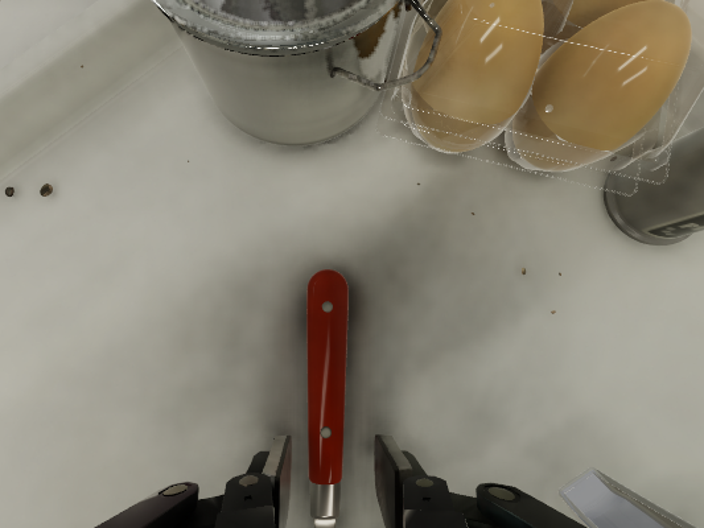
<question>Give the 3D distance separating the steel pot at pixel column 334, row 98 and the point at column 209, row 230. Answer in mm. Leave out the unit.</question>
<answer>82</answer>
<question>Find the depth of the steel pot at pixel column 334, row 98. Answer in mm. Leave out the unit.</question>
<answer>133</answer>
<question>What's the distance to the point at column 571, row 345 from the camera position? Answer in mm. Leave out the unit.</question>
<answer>162</answer>
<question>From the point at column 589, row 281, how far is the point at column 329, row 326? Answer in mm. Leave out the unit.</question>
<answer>124</answer>
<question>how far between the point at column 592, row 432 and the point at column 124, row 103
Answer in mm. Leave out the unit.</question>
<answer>268</answer>
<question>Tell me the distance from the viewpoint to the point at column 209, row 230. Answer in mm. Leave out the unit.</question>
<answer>158</answer>
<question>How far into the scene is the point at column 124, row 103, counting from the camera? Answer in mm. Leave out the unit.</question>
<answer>164</answer>
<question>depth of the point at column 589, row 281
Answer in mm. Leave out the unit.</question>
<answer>168</answer>
